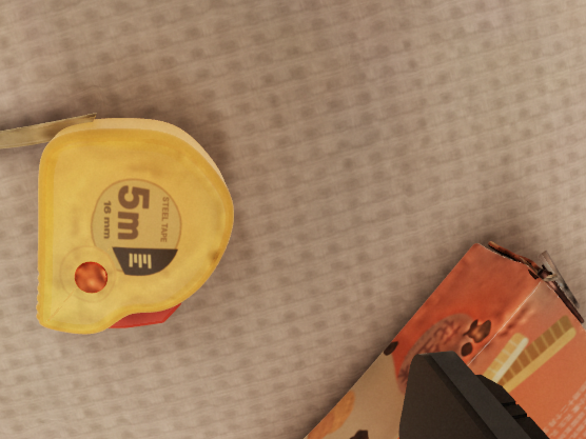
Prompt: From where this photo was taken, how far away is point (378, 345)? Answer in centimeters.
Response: Around 28.5 cm

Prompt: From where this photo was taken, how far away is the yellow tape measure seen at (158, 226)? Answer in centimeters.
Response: Around 21.2 cm

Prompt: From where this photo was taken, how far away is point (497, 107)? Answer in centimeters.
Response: Around 26.4 cm

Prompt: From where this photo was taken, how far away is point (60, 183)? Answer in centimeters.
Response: Around 20.1 cm

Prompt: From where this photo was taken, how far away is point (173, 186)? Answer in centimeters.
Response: Around 20.9 cm

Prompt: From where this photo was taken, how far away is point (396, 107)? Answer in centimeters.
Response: Around 25.6 cm

